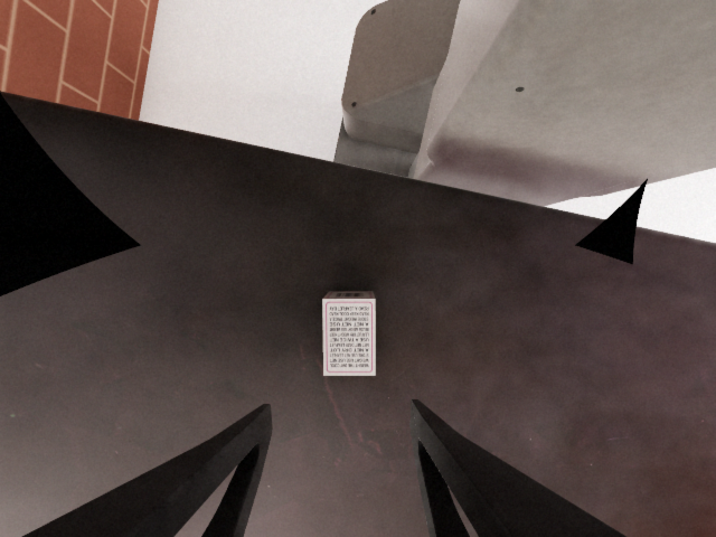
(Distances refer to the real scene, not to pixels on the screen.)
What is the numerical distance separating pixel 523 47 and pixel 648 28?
4.1 centimetres

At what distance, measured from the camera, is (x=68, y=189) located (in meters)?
0.012

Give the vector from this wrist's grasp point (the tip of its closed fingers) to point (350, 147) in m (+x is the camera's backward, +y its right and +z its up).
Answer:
(-0.548, -0.011, 0.361)

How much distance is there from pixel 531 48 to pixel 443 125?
92mm

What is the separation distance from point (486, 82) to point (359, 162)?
1.784 feet

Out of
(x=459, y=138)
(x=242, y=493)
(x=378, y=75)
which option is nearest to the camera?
(x=242, y=493)

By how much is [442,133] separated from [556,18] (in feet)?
0.371

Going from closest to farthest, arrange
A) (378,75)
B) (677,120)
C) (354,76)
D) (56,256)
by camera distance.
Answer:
(56,256), (677,120), (378,75), (354,76)

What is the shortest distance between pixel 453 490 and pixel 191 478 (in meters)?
0.063

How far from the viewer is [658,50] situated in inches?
4.29

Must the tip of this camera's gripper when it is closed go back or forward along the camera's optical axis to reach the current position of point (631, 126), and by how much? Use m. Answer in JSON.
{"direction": "forward", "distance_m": 0.043}

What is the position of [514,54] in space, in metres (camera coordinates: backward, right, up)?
(-0.125, 0.073, 0.100)

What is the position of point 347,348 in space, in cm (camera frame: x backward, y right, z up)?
(-15.9, -0.6, -4.7)

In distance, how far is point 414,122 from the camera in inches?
21.14

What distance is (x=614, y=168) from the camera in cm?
20.6

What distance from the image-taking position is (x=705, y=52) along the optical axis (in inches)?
4.15

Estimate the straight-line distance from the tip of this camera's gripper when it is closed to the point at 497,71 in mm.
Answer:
183

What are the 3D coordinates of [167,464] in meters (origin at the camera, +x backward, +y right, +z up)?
(-0.067, -0.047, -0.049)

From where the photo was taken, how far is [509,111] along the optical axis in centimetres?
16.6

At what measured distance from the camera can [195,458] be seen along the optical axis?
7.0 centimetres

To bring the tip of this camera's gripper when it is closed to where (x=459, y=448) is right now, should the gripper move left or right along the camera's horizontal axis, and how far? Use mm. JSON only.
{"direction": "right", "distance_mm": 34}

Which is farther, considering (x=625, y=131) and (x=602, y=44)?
(x=625, y=131)

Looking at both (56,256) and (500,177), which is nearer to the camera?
(56,256)

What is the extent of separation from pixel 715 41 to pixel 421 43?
0.478 metres

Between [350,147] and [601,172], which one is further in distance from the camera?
[350,147]

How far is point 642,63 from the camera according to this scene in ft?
0.379

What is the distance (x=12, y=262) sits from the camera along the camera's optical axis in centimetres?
1.3
